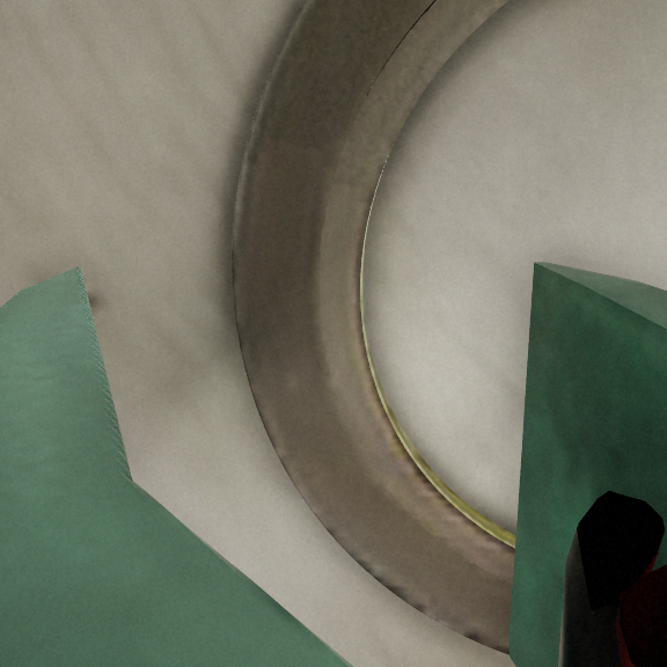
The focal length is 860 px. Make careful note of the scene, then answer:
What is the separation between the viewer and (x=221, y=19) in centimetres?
9.1

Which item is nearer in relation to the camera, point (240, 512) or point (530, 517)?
point (530, 517)

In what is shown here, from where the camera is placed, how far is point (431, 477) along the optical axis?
4.07 inches

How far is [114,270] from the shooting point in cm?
10.1

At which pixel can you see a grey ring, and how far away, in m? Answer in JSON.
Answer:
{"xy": [446, 570], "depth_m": 0.107}

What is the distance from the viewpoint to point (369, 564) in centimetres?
10.7

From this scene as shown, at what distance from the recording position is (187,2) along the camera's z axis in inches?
3.56

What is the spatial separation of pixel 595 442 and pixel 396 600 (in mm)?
56

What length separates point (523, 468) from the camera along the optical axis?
0.078m

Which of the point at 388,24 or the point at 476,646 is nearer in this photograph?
the point at 388,24

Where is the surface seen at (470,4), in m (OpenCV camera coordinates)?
(0.014, -0.033, 0.085)

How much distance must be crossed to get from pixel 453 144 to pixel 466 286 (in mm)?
16

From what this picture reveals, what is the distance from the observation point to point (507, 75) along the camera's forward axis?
0.090 meters

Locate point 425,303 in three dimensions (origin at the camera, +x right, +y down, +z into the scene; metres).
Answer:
(0.011, -0.003, 0.099)

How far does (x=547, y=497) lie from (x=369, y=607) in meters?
0.047

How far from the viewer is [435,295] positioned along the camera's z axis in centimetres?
9.9

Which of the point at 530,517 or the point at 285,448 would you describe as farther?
the point at 285,448
